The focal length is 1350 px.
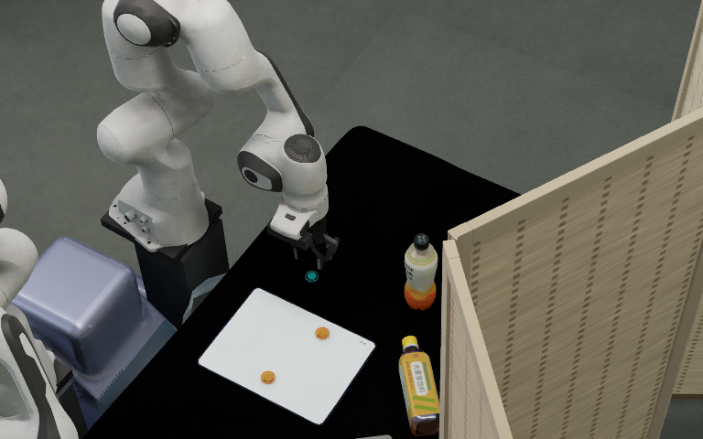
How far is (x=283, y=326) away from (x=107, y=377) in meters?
0.419

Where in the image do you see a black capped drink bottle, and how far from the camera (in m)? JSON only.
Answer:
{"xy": [422, 295], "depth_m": 2.750}

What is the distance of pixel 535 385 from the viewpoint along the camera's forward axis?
6.948 ft

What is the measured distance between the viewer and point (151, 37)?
7.761 feet

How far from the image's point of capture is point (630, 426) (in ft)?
8.060

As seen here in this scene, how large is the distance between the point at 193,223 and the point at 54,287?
0.319m

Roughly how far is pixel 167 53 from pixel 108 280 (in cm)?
54.1

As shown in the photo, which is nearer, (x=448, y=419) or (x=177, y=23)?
(x=448, y=419)

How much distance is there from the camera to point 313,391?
2.677 meters

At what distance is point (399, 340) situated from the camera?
2754mm

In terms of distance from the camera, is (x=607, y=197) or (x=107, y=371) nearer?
(x=607, y=197)

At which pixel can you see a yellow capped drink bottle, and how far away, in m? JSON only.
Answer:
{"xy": [427, 402], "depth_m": 2.589}

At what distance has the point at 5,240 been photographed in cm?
239.2

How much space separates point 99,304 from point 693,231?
1292 millimetres

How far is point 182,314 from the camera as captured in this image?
307.6cm

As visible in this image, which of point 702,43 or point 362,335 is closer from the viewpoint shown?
point 702,43

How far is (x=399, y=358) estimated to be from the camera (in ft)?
8.945

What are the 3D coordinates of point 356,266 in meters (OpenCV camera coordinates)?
(0.011, 0.100, 2.876)

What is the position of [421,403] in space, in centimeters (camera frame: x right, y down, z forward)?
(13.4, 35.3, 258.7)

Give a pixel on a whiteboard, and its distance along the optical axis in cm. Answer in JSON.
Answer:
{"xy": [274, 341], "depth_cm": 275.5}
